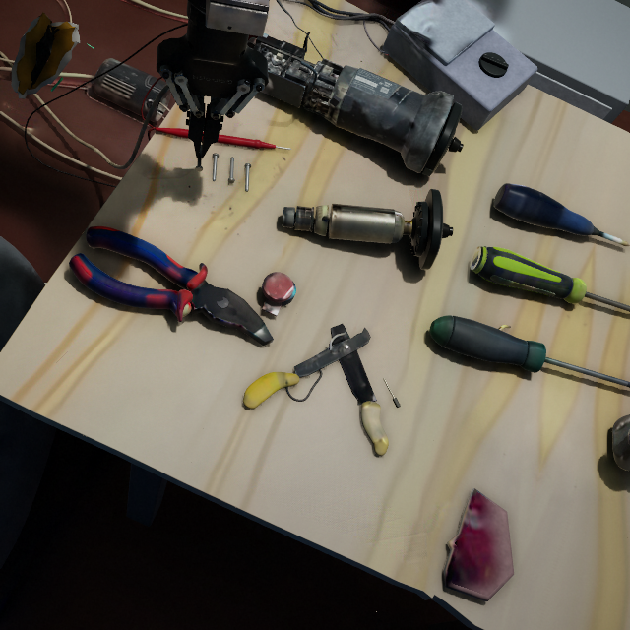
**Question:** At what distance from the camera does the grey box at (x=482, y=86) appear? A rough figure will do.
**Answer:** 87 centimetres

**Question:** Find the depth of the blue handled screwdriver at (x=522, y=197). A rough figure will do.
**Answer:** 82 centimetres

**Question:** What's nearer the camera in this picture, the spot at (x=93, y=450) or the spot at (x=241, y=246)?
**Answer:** the spot at (x=241, y=246)

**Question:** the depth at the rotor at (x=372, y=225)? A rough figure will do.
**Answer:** 75 centimetres

